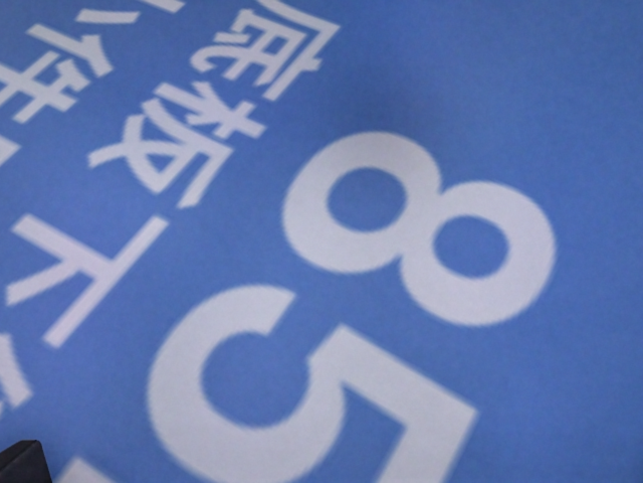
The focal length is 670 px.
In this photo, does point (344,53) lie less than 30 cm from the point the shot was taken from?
Yes.
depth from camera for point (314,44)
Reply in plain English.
The distance between the lens and point (314,44) is 17.1 cm.
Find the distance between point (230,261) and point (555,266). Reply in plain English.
The Euclidean distance from point (230,261) to point (555,266) measures 6.4 cm.
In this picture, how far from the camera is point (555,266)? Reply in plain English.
Point (555,266) lies at roughly 13.1 cm from the camera.
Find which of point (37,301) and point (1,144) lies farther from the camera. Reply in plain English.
Between point (1,144) and point (37,301), the one that lies farther from the camera is point (1,144).
